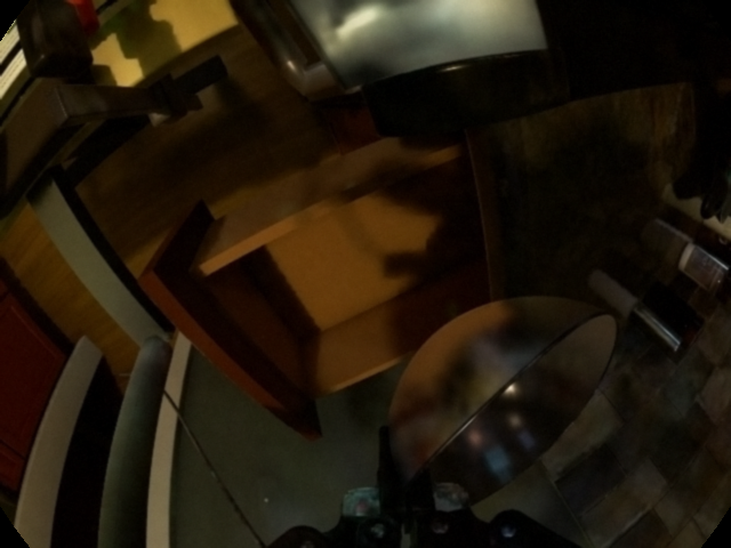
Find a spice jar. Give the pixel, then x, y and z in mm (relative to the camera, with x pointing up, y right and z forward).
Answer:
(693, 270), at (6, 460, 234)

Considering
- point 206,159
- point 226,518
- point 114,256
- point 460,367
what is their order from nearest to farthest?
1. point 460,367
2. point 114,256
3. point 226,518
4. point 206,159

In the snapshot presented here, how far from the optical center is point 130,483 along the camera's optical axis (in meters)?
0.111

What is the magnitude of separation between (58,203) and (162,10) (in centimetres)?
15.9

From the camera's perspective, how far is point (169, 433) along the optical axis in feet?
1.325

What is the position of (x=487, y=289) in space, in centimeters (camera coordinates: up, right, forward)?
(-1.8, 14.4, 33.4)

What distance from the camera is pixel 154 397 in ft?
0.577

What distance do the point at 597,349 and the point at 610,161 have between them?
0.369ft

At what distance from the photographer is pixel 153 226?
88.6 cm

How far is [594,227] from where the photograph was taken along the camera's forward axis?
0.154 metres

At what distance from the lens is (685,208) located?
0.653ft

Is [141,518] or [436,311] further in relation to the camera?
[436,311]

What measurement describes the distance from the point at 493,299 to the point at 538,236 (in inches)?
2.59

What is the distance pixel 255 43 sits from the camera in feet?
2.249

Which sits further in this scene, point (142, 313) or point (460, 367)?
point (142, 313)

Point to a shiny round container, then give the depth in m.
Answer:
(511, 409), 0.151 m

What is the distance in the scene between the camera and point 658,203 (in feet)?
0.558

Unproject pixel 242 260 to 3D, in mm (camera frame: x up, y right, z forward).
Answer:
(14, -131, 299)

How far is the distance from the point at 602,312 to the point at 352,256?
276 millimetres
